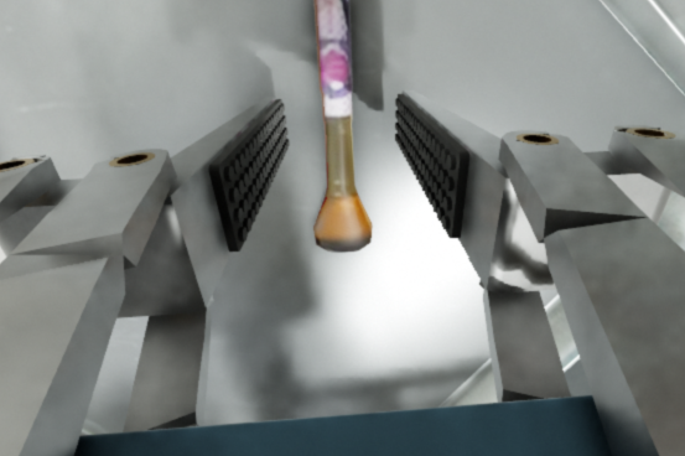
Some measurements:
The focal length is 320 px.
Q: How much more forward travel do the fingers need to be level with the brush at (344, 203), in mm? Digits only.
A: 16
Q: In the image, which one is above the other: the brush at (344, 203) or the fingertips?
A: The fingertips.
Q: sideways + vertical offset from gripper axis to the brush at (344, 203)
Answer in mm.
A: 1 right, 47 down
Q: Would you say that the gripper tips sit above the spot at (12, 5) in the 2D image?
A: No.
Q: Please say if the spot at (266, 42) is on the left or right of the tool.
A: left
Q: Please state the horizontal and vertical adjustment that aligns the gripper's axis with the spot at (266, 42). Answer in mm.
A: 34 left, 29 up
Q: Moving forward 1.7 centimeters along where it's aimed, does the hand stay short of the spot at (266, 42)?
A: Yes.
